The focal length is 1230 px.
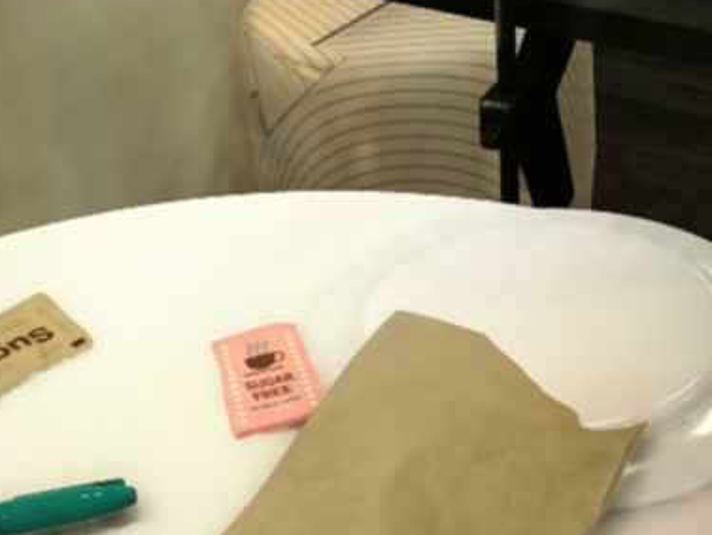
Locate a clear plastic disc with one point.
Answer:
[641,326]

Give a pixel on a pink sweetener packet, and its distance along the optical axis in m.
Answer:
(267,369), 0.469 m

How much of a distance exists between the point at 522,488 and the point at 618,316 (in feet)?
0.305

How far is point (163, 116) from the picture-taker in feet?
5.271

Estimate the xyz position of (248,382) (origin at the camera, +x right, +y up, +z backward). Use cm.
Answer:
(-4.1, -4.4, -46.4)

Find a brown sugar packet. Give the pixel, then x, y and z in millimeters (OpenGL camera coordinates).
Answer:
(8, 360), at (-141, -37, -490)

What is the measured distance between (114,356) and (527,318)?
165 mm

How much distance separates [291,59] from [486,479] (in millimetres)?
1097

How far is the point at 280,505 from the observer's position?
15.93 inches

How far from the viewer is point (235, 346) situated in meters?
0.485

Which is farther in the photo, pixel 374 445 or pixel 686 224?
pixel 686 224

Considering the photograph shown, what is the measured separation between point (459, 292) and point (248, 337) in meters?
0.086

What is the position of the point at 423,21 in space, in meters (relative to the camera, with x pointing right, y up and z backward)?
(0.079, 0.289, -1.460)

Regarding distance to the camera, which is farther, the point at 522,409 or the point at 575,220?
the point at 575,220

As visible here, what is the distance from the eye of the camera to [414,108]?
1409 mm

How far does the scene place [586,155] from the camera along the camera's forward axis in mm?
1582

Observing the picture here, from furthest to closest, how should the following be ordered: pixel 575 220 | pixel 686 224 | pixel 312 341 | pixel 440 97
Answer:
1. pixel 686 224
2. pixel 440 97
3. pixel 575 220
4. pixel 312 341

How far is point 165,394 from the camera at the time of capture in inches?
18.40

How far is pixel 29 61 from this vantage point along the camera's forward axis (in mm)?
1428

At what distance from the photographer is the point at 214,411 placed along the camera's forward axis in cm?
45.6
